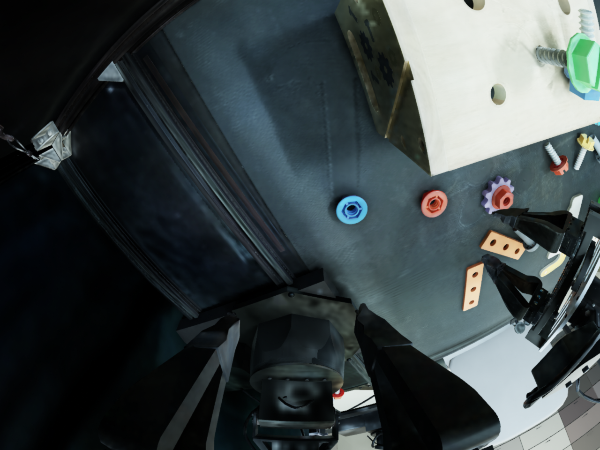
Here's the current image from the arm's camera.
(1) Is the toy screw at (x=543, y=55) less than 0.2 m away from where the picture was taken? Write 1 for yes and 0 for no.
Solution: 1
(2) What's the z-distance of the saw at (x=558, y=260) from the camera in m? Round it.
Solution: 0.34 m
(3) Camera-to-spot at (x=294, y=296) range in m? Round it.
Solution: 0.31 m
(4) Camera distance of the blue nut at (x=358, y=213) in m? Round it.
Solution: 0.28 m
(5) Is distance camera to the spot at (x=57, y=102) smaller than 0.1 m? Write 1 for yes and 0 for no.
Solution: 0
